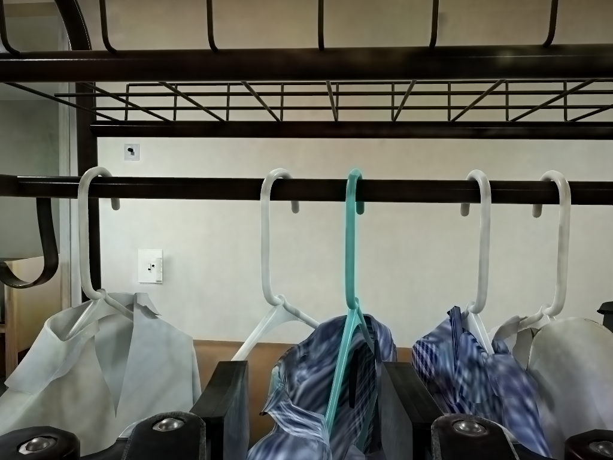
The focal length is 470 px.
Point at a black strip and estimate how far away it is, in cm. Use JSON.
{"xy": [354, 363], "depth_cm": 48.8}
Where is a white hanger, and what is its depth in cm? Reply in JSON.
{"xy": [279, 309], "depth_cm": 35.4}
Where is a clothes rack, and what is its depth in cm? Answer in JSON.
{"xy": [306, 65], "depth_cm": 24.0}
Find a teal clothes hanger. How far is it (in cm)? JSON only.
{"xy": [352, 311], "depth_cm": 34.4}
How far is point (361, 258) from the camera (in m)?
2.071
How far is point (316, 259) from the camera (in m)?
2.092
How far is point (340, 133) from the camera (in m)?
0.448
